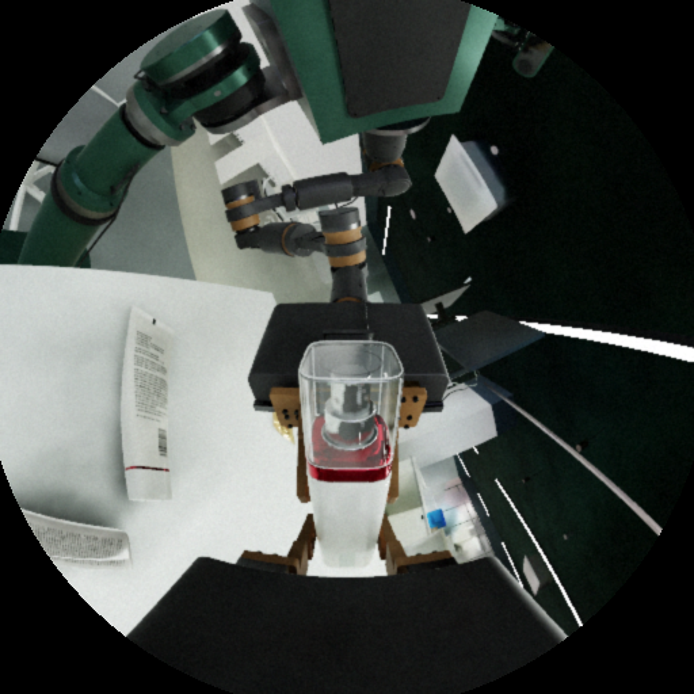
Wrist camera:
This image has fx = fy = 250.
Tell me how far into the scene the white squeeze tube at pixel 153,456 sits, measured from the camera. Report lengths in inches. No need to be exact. 6 in
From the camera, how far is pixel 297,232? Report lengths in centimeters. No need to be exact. 35 cm
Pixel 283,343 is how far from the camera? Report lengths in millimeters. 180 mm
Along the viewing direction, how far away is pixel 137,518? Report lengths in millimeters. 115 mm
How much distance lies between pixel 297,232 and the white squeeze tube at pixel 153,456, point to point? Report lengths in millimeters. 341 mm
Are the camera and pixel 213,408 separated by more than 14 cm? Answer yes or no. Yes
